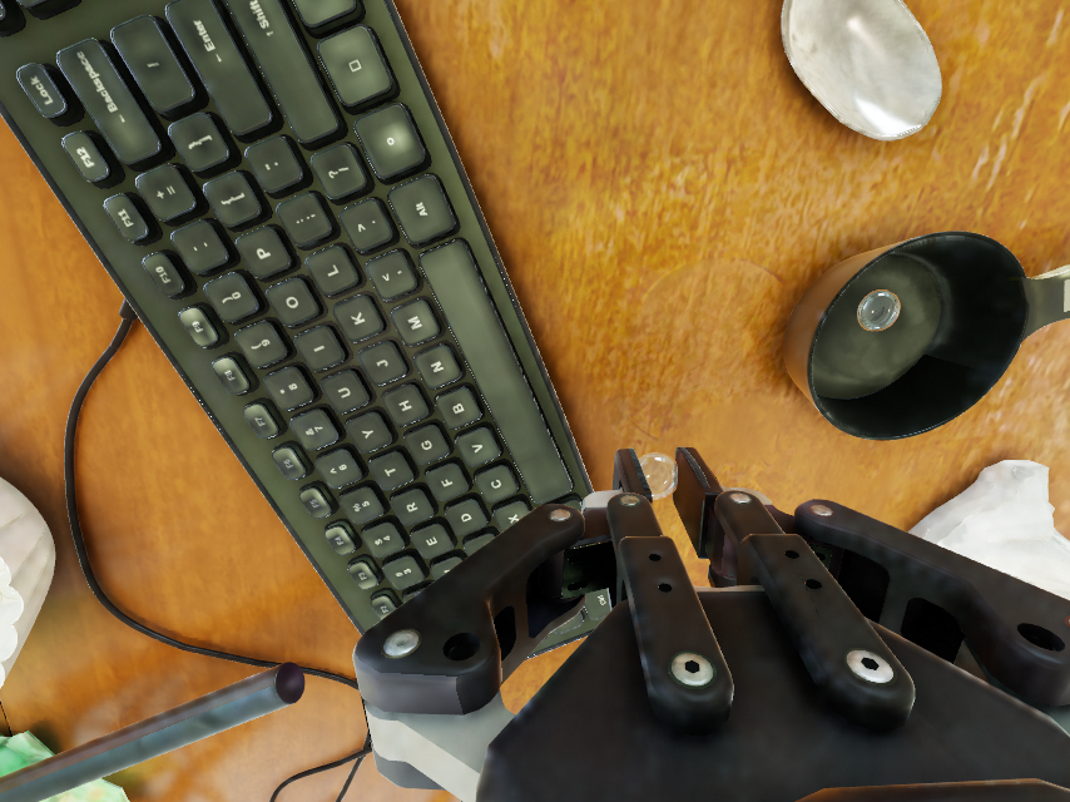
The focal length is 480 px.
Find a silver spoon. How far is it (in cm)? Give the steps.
Pixel: (873, 52)
Edge pixels: (788, 57), (935, 57)
Size in pixels = 935 − 788 = 147 px
Physical size ≈ 5.1 cm
Depth = focal length × physical size / size in pixels = 480 × 5.1 / 147 = 16.7 cm
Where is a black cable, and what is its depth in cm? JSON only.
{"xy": [69, 432], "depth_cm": 21.5}
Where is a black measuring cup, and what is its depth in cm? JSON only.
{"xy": [897, 384], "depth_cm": 22.2}
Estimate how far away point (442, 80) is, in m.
0.180
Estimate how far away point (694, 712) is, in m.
0.062
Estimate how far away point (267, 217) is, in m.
0.175
